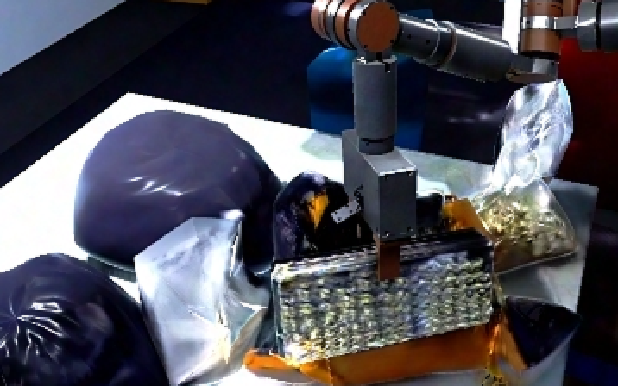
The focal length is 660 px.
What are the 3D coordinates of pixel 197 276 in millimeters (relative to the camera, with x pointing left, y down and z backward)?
(185, 140, -1091)

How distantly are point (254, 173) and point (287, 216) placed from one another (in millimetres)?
150

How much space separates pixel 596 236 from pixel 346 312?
989 millimetres

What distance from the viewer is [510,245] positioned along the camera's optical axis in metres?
1.168

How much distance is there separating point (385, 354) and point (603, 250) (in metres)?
0.808

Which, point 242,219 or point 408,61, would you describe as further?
point 408,61

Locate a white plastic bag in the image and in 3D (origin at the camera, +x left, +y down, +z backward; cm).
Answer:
[178, 273], at (21.4, 13.2, -107.9)

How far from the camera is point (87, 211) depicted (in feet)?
3.974

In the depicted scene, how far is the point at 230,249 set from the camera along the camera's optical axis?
44.38 inches

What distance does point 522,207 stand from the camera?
1234mm

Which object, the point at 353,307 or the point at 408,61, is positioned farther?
the point at 408,61

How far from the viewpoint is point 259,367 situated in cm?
103.7

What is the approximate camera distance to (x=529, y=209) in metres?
1.226

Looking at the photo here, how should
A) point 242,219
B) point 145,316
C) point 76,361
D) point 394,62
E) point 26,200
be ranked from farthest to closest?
1. point 26,200
2. point 242,219
3. point 145,316
4. point 76,361
5. point 394,62

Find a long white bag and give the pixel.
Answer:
(546, 121)

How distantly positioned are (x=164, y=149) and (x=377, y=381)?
58.5 centimetres

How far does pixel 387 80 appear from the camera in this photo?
708 millimetres

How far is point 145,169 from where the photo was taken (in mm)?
1198

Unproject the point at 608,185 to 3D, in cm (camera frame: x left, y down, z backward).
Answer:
(-111.4, -2.8, -243.1)
